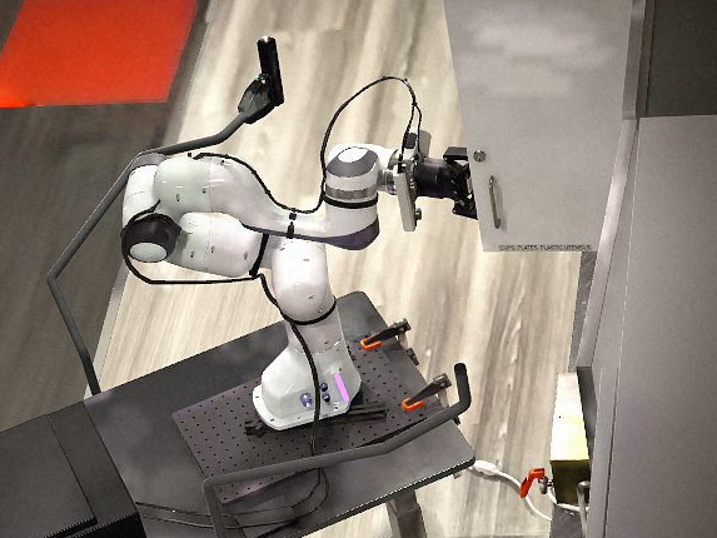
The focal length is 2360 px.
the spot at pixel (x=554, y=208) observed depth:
4.28m
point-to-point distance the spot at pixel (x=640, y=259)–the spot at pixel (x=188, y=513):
1.95m
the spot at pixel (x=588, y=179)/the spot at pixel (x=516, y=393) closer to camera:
the spot at pixel (x=588, y=179)
